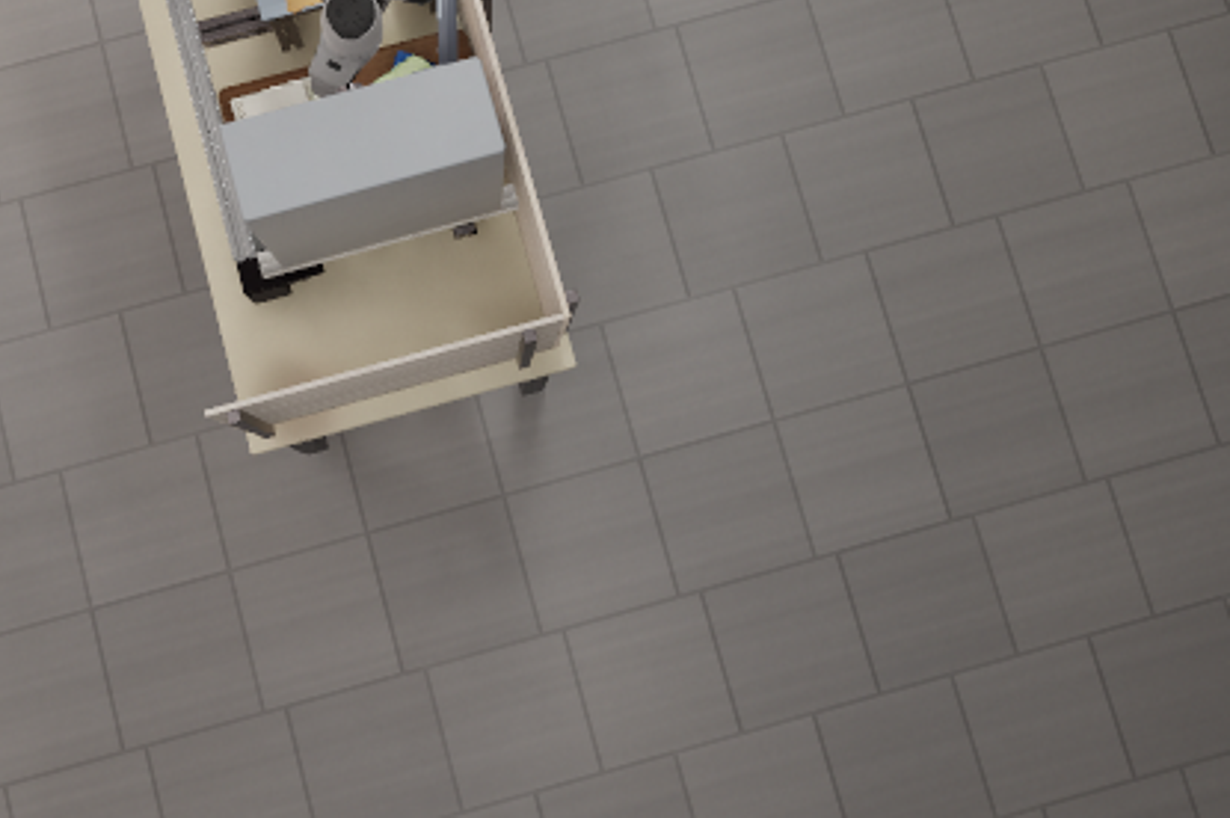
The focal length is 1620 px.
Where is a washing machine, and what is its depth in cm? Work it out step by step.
Pixel: (434, 128)
Edge pixels: (237, 200), (500, 130)
Size in pixels = sqrt((500 - 237)^2 + (200 - 130)^2) = 272 px
Actual size ≈ 37.6 cm
Distance from the camera = focal length * actual size / size in pixels = 1620 * 37.6 / 272 = 223.9 cm
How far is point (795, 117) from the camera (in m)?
3.63
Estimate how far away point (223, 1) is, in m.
2.92
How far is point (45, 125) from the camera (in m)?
3.64
